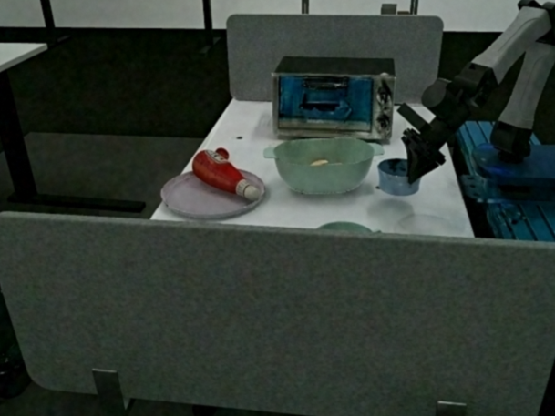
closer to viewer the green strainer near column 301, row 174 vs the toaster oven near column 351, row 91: green strainer
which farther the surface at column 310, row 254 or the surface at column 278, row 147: surface at column 278, row 147
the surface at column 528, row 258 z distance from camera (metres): 0.7
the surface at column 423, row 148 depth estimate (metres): 1.2
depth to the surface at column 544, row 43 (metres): 1.3
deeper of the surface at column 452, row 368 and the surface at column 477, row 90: surface at column 477, row 90
